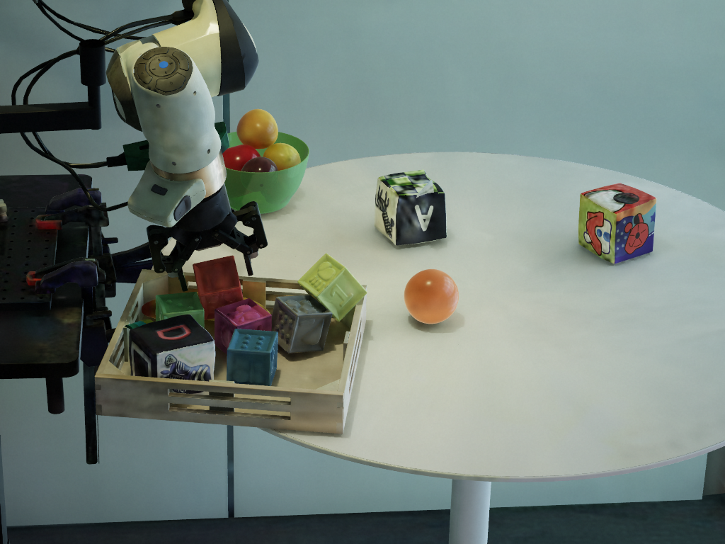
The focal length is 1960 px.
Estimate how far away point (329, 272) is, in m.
2.503
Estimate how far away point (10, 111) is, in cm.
216.7
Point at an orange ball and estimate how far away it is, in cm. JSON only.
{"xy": [427, 297], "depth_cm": 255.0}
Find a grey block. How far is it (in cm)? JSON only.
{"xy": [292, 321], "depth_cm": 247.6}
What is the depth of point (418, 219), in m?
2.771
